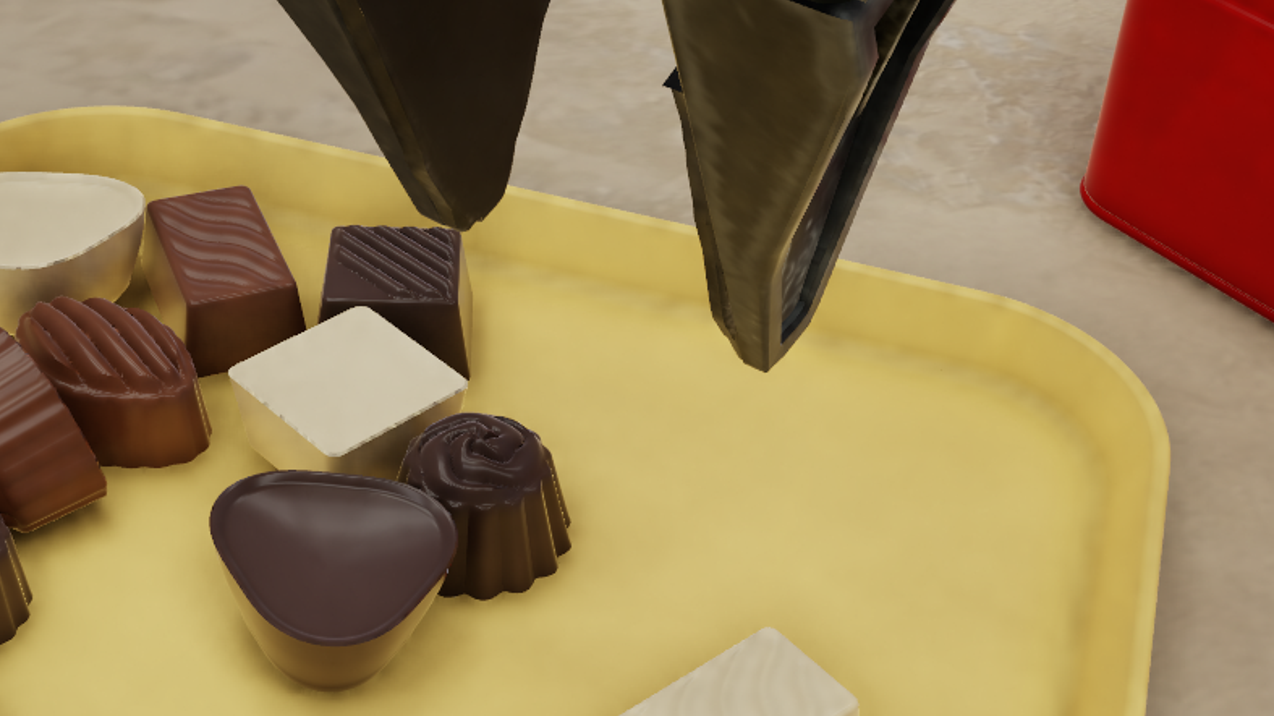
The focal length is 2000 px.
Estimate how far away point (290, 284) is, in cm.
32.9
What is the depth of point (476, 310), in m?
0.350
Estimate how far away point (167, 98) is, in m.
0.408
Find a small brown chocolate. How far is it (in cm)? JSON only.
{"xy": [0, 412], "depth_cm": 29.0}
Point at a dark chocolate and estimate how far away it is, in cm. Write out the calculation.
Location: (285, 532)
Edges: (317, 691), (339, 473)
Apparent size = sqrt((339 - 317)**2 + (691 - 473)**2) = 219 px
Actual size ~ 3.2 cm
Distance from the camera = focal length * actual size / apparent size = 2000 * 3.2 / 219 = 29.2 cm
